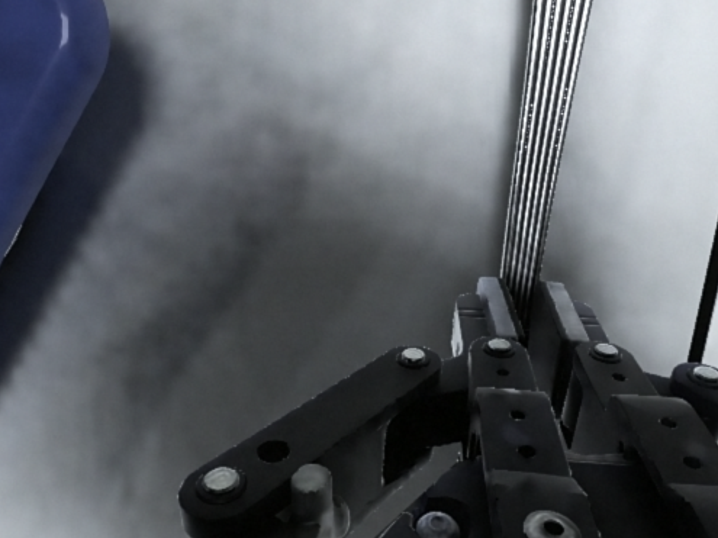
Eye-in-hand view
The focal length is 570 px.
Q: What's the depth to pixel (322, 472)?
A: 0.084 m.
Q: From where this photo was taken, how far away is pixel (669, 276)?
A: 0.172 m.
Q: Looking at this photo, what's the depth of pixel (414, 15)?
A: 0.171 m.
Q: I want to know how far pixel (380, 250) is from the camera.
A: 0.180 m.
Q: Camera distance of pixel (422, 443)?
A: 0.116 m.
